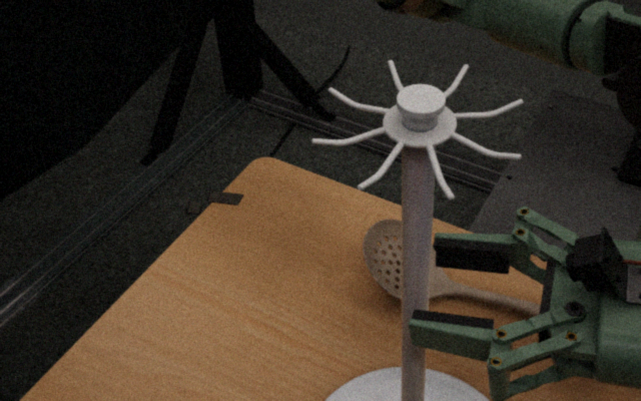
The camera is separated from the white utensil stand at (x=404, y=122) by 0.4 m.
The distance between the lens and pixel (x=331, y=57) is 2.2 m.
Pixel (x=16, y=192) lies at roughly 1.9 m from the camera.
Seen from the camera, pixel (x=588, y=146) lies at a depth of 1.3 m.
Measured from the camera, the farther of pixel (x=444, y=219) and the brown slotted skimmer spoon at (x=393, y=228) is pixel (x=444, y=219).
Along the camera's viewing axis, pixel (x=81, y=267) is 1.7 m out.
